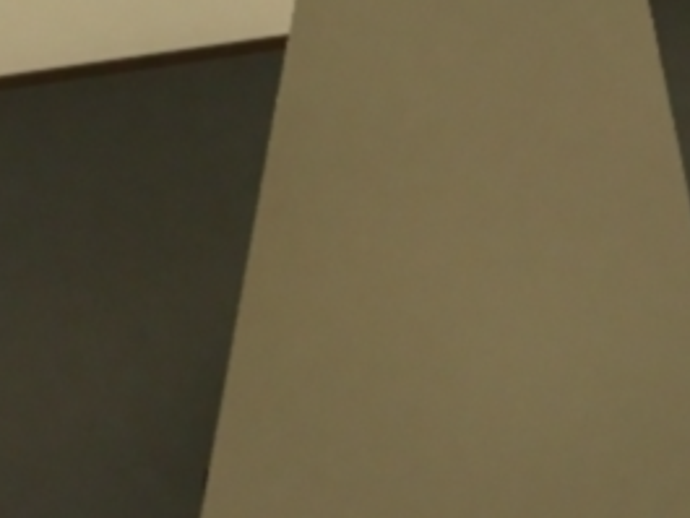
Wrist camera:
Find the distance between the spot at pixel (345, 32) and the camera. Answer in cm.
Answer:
10.6cm
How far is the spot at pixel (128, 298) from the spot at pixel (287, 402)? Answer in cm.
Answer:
11.6cm
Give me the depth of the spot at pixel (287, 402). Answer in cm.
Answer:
8.0cm
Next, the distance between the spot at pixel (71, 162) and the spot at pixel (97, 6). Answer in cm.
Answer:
8.4cm
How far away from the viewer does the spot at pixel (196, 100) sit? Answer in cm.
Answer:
21.9cm
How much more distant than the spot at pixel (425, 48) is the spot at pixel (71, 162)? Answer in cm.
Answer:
10.9cm
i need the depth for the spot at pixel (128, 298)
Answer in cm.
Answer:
19.0cm
